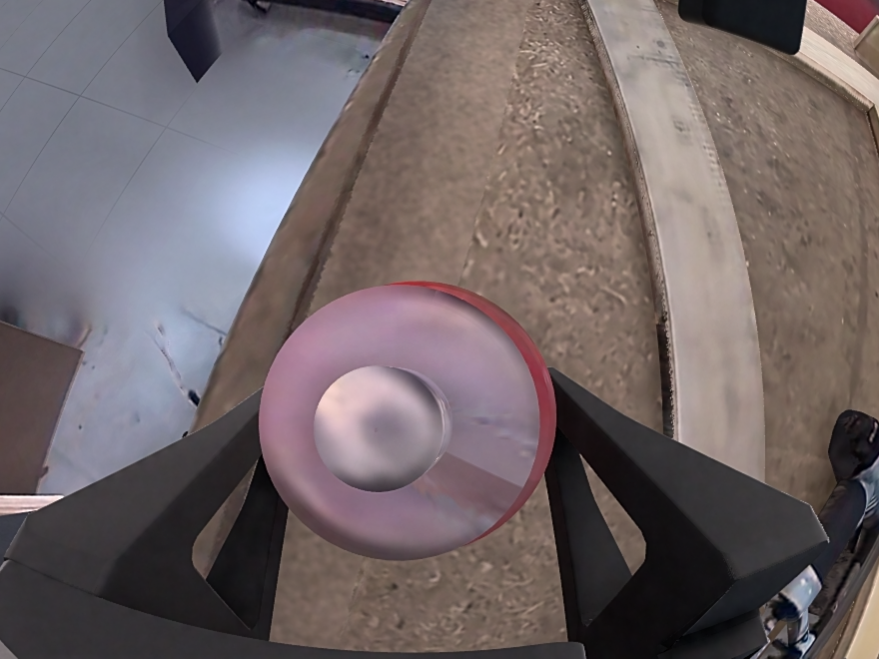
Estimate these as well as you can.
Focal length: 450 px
Query: how far till the fingertips are even with the light wooden plank at pixel (695, 214)
A: 440 millimeters
B: 286 millimeters
C: 679 millimeters
D: 185 millimeters
Result: D
Query: You're trying to reach the light wooden plank at pixel (695, 214). Move left or right?
A: left
B: right
Result: B
